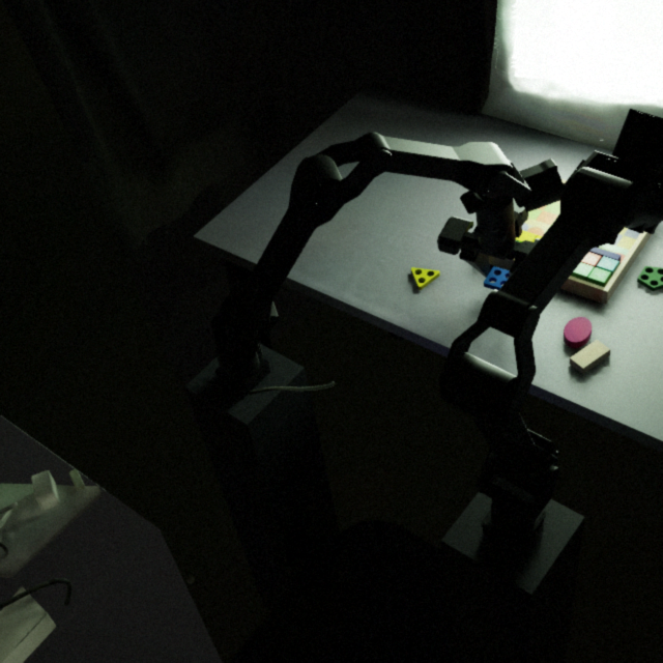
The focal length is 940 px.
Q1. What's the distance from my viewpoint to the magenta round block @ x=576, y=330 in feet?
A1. Approx. 4.9 ft.

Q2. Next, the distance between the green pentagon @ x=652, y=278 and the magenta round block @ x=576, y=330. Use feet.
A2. Approx. 0.6 ft.

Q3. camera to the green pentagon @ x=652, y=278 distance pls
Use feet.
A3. Approx. 5.1 ft.

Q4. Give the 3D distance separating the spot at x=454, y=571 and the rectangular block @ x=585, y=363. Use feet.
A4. Approx. 1.3 ft.

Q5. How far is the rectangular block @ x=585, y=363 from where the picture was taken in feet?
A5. Approx. 4.7 ft.

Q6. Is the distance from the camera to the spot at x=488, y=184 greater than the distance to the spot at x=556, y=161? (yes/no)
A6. No.

